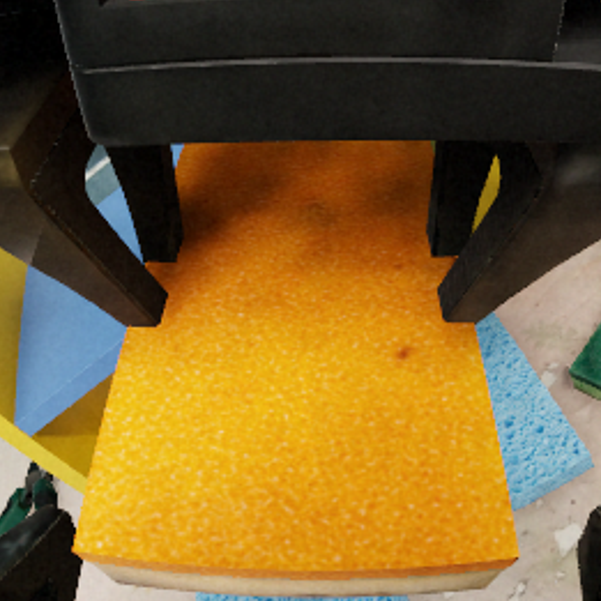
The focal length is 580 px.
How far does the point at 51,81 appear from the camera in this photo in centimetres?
6.9

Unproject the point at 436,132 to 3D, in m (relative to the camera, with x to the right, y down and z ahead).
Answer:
(0.013, -0.016, 0.054)

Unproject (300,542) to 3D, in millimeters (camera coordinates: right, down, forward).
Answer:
(0, 36, 83)

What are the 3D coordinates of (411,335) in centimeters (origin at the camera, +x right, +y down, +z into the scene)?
(2.0, 0.7, 10.8)

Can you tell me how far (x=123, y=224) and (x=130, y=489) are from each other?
0.318 meters

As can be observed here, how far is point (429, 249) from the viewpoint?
122mm

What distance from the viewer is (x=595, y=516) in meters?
0.089

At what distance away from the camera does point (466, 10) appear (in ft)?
0.145

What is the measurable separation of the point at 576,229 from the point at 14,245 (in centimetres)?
8.0

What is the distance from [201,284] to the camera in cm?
11.9

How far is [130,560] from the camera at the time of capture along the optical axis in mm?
82

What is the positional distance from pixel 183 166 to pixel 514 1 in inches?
4.56

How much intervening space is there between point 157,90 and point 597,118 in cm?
4.4

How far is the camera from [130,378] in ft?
0.340

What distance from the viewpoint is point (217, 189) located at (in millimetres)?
140

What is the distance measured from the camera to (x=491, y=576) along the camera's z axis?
8.8 cm
